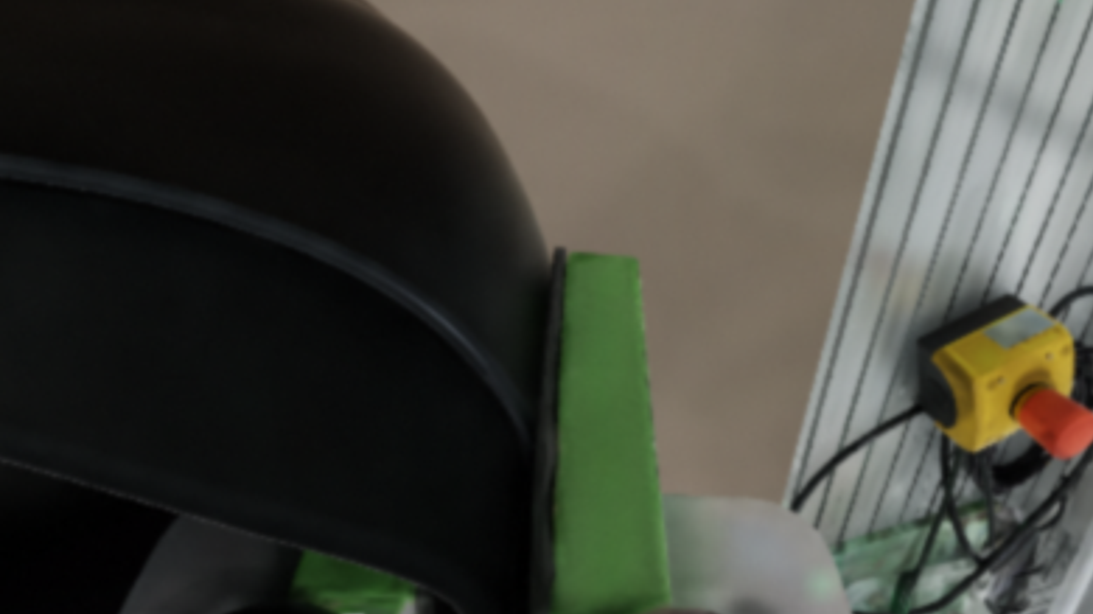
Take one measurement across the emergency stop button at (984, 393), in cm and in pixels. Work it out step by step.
Actual span ≈ 10.3 cm
Opposite edges: (925, 413), (1073, 364)
Apparent span = √((1073 − 925)² + (413 − 364)²) = 156 px
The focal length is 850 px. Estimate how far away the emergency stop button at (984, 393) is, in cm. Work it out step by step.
Distance from the camera = focal length × actual span ÷ apparent span = 850 × 10.3 ÷ 156 = 56.1 cm
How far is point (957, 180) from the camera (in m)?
0.508
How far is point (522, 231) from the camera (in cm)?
7.8
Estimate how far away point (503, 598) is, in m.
0.051
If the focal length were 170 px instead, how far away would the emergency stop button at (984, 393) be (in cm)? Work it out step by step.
Distance from the camera = focal length × actual span ÷ apparent span = 170 × 10.3 ÷ 156 = 11.2 cm
